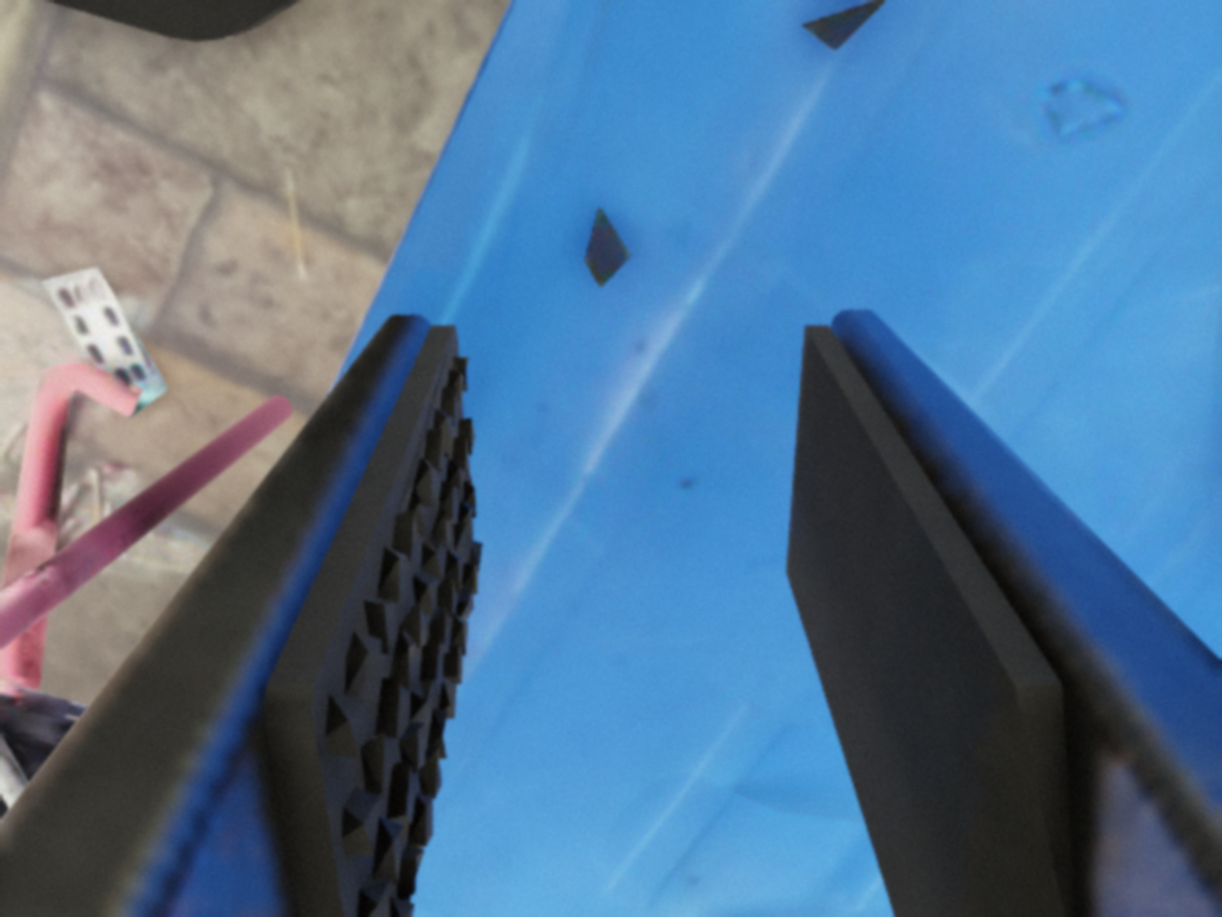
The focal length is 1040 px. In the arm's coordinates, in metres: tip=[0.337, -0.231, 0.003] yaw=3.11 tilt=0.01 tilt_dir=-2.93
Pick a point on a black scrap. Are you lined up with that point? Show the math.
Black scrap: at (600, 256)
Where the gripper would land: (611, 240)
Offset right in the image ~ -0.002 m
Offset up in the image ~ -0.002 m
Image right, in the arm's axes = (cos(yaw), sin(yaw)) = (cos(3.11), sin(3.11)) = (-1.000, 0.032)
Image up, in the arm's axes = (-sin(yaw), cos(yaw)) = (-0.032, -1.000)
Move = offset right * image right + offset up * image up = -0.002 * (-1.000, 0.032) + (-0.002) * (-0.032, -1.000) = (0.002, 0.002) m
Target = tip + move = (0.337, -0.231) + (0.002, 0.002) = (0.339, -0.229) m
Length of the move = sqrt(0.002**2 + 0.002**2) = 0.003 m
Lined up (within 0.02 m)? 0.003 < 0.02, so yes
